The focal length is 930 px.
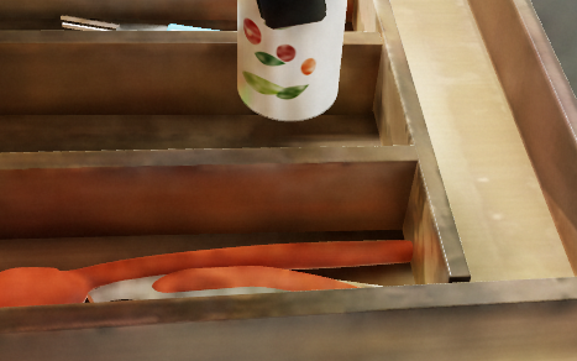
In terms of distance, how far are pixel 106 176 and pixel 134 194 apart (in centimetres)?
1.4

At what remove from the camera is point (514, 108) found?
443 mm

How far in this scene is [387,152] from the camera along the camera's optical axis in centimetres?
36.2

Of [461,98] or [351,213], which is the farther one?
[461,98]

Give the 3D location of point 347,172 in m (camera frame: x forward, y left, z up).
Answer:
(0.361, -0.023, 0.003)

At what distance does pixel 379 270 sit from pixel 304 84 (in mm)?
82

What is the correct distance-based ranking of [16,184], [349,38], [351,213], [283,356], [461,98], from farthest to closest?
[461,98], [349,38], [351,213], [16,184], [283,356]

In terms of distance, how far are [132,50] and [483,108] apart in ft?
0.56

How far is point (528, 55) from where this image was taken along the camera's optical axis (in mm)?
421

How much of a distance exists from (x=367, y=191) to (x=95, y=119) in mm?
132

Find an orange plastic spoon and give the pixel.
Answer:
[10,284]

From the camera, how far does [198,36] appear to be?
0.40m

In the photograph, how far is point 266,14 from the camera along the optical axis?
31.8 centimetres

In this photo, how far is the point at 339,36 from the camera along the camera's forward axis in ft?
1.15

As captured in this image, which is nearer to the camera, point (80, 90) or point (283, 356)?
point (283, 356)

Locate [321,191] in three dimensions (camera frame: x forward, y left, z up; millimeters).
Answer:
(368, -13, -4)

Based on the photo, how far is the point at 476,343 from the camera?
334mm

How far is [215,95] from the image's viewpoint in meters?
0.42
